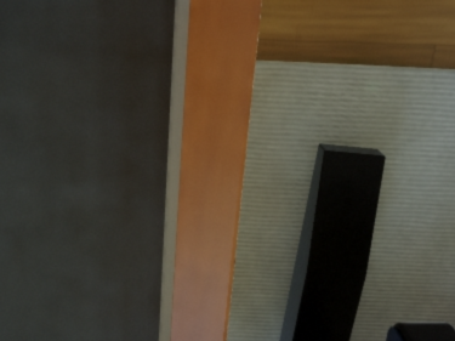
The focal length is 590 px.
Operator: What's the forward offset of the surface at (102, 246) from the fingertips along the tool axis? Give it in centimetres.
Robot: 30.1
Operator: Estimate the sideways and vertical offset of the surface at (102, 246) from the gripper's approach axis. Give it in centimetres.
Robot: left 3.2 / down 14.3
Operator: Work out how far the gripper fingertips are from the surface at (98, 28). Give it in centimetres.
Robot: 30.5
